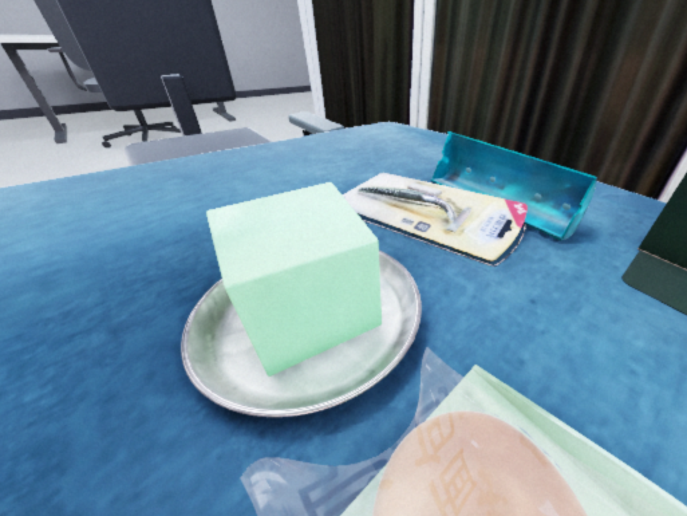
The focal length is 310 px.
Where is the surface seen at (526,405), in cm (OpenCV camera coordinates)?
(9.0, 7.1, 13.2)

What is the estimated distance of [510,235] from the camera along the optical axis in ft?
0.80

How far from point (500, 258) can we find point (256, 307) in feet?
0.64

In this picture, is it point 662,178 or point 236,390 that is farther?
point 662,178

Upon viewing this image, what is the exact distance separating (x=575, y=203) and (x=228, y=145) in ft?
3.73

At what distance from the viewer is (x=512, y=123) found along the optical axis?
47.1cm

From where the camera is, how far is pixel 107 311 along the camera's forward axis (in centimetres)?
23.9

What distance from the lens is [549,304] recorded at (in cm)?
19.1

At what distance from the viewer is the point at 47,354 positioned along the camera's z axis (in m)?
0.21

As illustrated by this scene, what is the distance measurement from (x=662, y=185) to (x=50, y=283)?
63.7cm

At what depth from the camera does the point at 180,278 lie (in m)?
0.26

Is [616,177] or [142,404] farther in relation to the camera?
[616,177]

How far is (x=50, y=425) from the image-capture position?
0.18 metres

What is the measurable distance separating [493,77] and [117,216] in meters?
0.55

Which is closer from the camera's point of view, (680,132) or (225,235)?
(225,235)

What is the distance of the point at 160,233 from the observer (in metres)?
0.32

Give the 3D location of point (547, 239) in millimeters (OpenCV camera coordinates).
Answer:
(193, -18, 252)
